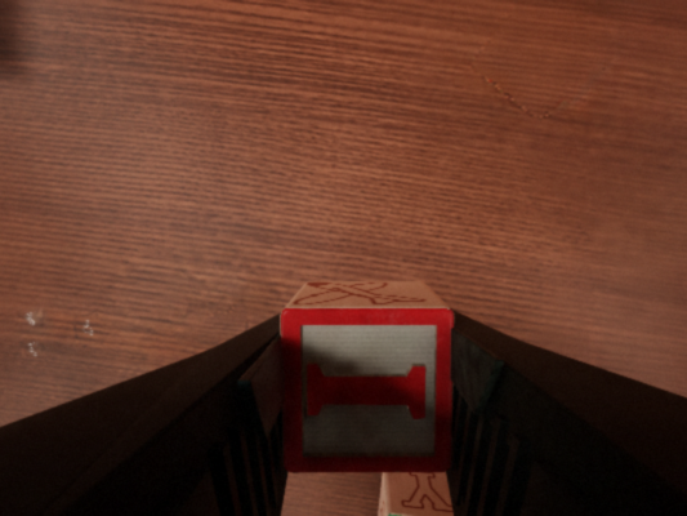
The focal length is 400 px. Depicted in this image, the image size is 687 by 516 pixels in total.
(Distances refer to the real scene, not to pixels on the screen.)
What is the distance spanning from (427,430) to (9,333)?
18.0 cm

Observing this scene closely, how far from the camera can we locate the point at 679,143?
5.74 inches

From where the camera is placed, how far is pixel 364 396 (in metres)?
0.069

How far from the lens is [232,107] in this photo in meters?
0.156

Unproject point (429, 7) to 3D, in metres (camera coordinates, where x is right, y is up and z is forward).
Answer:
(0.032, 0.093, 0.148)

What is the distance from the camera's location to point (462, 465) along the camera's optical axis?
6.4cm

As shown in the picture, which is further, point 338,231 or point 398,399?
point 338,231

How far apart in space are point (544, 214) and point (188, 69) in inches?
5.79

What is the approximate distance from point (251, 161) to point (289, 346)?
10.6 centimetres

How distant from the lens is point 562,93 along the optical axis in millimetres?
147

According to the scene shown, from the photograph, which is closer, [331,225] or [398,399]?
[398,399]

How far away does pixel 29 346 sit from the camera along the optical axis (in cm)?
16.9

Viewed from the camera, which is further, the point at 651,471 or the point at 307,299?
the point at 307,299

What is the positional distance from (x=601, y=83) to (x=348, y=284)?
131 mm

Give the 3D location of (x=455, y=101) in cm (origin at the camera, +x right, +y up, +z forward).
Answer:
(4.2, 5.9, 15.0)

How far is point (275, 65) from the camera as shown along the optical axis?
0.153 meters

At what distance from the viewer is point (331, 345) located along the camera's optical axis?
0.227ft

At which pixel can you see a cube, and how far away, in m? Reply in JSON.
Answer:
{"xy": [370, 418], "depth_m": 0.070}
